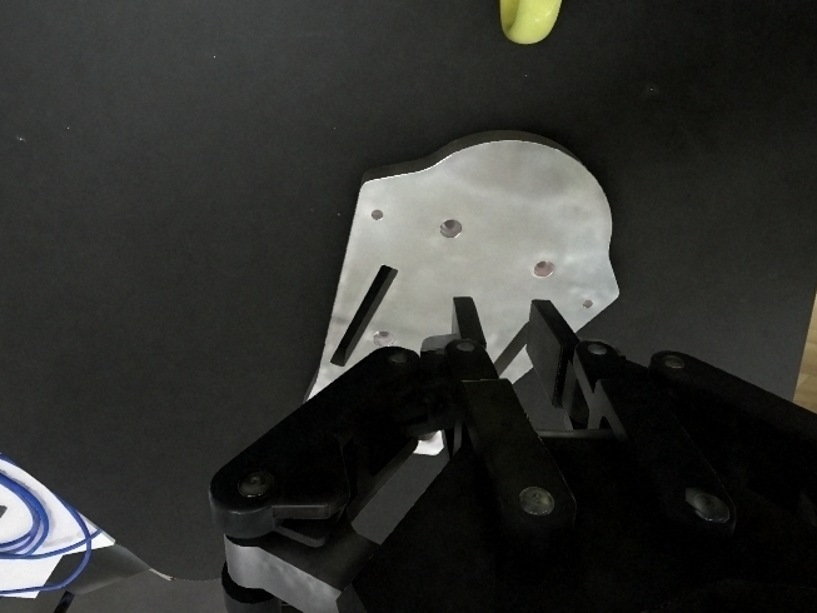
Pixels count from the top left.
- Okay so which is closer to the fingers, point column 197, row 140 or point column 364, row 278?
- point column 364, row 278
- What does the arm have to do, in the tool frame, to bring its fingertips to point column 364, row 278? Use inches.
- 2.5 in left, then 1.2 in down, then 5.1 in forward
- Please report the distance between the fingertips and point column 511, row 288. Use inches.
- 5.7 in
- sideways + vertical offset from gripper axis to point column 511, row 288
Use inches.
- 1.3 in right, then 1.6 in down
